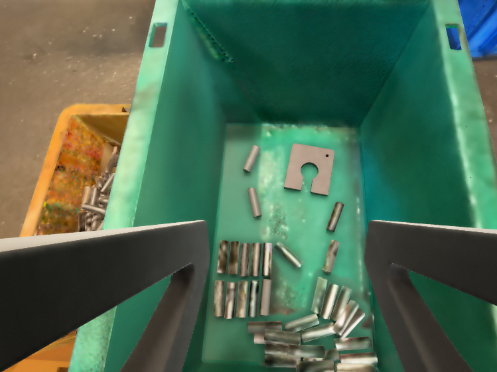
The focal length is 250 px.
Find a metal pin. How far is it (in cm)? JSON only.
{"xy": [355, 367], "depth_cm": 22.0}
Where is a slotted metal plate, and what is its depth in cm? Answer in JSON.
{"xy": [320, 158], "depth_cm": 28.9}
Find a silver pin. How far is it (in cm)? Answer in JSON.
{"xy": [251, 302], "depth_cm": 24.3}
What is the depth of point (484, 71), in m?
0.540
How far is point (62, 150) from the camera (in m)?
0.311
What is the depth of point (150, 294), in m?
0.146
